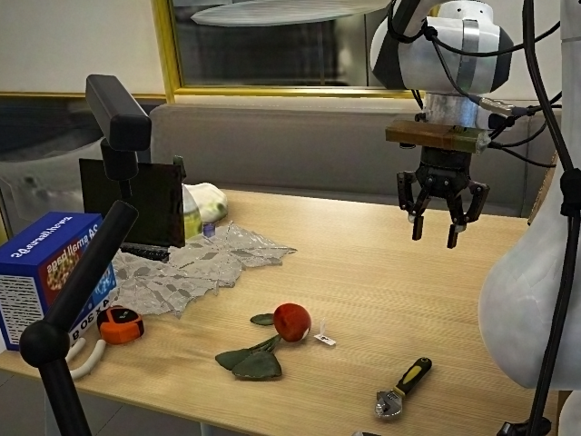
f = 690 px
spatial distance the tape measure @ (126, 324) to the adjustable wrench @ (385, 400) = 2 feet
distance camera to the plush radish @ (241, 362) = 4 feet
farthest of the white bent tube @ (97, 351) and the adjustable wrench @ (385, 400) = the white bent tube
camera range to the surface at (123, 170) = 2 feet
